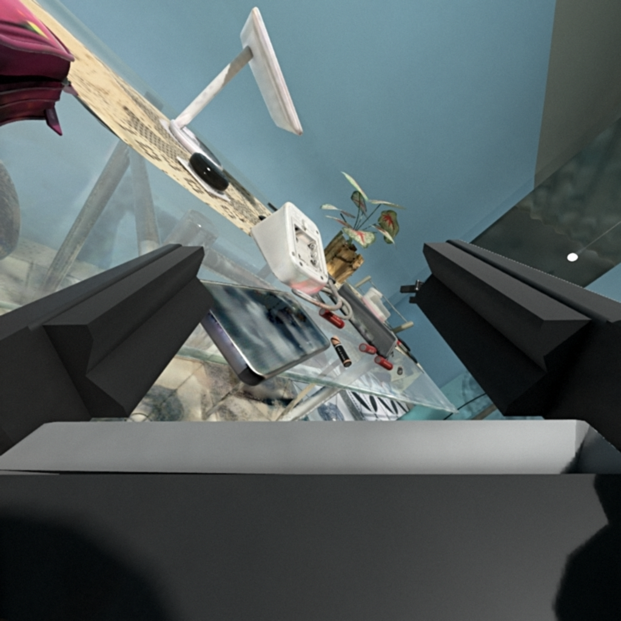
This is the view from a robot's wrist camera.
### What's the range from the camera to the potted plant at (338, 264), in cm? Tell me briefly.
80.3 centimetres from the camera.

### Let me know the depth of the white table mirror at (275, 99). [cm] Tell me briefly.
50.1 centimetres.

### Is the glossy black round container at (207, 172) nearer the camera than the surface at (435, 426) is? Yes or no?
no

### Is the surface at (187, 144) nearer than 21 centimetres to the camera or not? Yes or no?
no

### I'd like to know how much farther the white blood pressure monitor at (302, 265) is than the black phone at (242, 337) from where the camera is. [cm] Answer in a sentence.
My estimate is 19.3 centimetres.

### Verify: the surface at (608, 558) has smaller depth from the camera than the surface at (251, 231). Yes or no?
yes

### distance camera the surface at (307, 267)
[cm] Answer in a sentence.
Its depth is about 37.3 centimetres.

